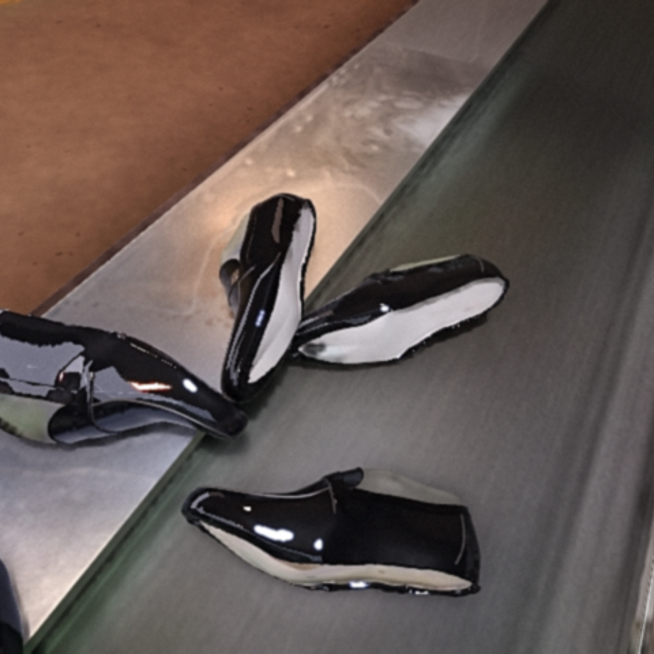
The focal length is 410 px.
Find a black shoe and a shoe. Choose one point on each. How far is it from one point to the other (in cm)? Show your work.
Black shoe: pixel (337, 333), depth ≈ 44.9 cm
Shoe: pixel (368, 544), depth ≈ 35.1 cm
Gap across the image ≈ 18.3 cm
Depth gap = 44.9 − 35.1 = 9.8 cm
Distance = √(gap across the image² + depth gap²) = √(18.3² + 9.8²) = 20.8 cm
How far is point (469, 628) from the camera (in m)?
0.392
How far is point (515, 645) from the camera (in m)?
0.391
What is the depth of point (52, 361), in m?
0.352
